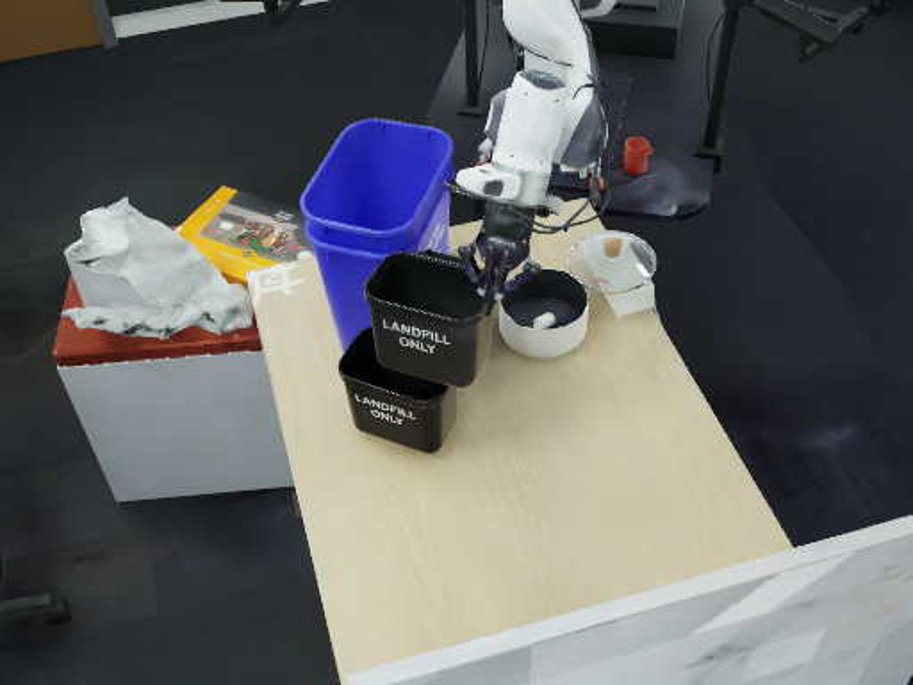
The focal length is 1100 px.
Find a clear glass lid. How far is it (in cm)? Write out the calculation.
Position in the image: (608, 268)
Opposite edges: (567, 262), (655, 262)
Span in pixels = 655 - 567 = 88 px
True span ≈ 16.8 cm
Distance from the camera = focal length × true span / span in pixels = 1100 × 16.8 / 88 = 210.0 cm
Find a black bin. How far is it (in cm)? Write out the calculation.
Position in the image: (412, 291)
Opposite edges: (365, 297), (492, 332)
Span in pixels = √((492 - 365)² + (332 - 297)²) = 132 px
True span ≈ 20.4 cm
Distance from the camera = focal length × true span / span in pixels = 1100 × 20.4 / 132 = 170.0 cm
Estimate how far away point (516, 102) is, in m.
1.527
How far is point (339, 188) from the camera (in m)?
1.927
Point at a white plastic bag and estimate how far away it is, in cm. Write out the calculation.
Position in the image: (132, 257)
Opposite edges: (156, 336), (162, 223)
Span in pixels = √((162 - 156)² + (336 - 223)²) = 113 px
True span ≈ 23.4 cm
Distance from the camera = focal length × true span / span in pixels = 1100 × 23.4 / 113 = 227.8 cm
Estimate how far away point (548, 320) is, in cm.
204.8
